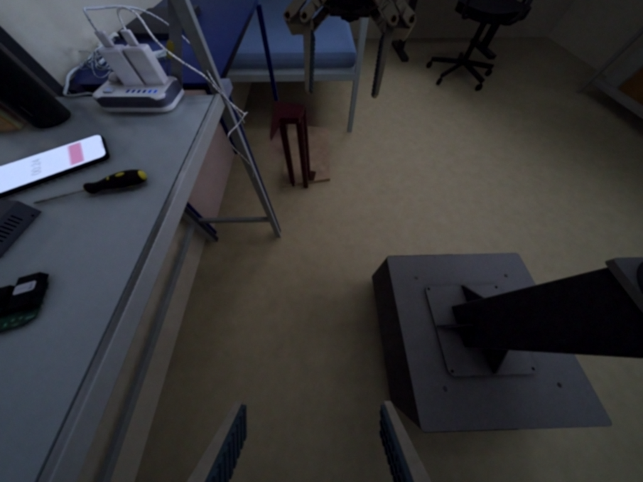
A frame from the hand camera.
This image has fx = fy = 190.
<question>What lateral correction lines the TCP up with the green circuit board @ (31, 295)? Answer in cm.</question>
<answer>Close to 31.6 cm left.</answer>
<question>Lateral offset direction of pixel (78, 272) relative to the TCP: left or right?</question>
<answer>Pixel (78, 272)? left.</answer>
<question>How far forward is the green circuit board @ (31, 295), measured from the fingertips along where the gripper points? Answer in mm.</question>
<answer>Around 88 mm to go.</answer>
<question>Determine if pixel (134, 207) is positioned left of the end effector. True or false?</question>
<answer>True</answer>
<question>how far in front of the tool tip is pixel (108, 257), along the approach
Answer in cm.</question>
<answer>12.4 cm in the pointing direction.</answer>
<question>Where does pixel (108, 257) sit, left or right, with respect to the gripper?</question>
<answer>For pixel (108, 257), it's left.</answer>
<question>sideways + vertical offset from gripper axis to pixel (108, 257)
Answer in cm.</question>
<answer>Move the gripper 26.9 cm left and 7.7 cm up.</answer>
